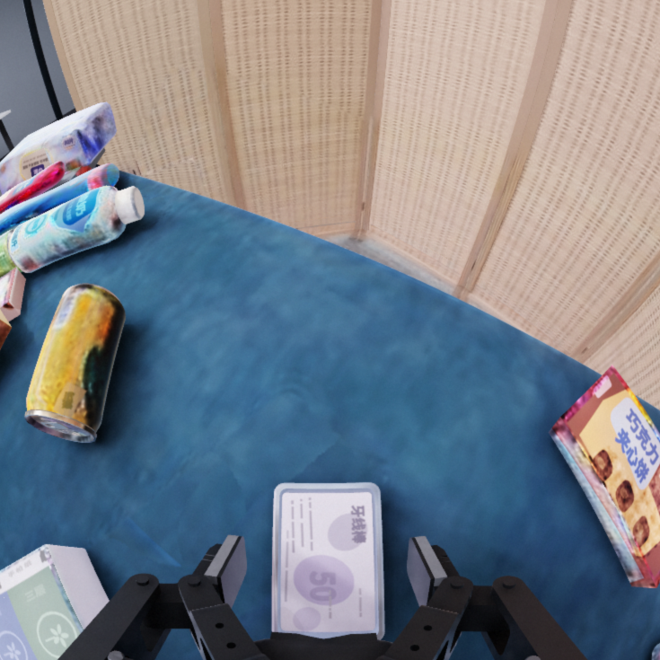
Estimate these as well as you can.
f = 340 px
How far does the camera sit from the yellow can located at (81, 314)?

19.7 cm

which is deeper the chocolate snack box located at (597, 457) or the light blue bottle located at (65, 229)

The light blue bottle

Give me the depth of the surface at (550, 576).

14.6 cm

What's the depth of the surface at (563, 215) in this frame?

77.7 cm

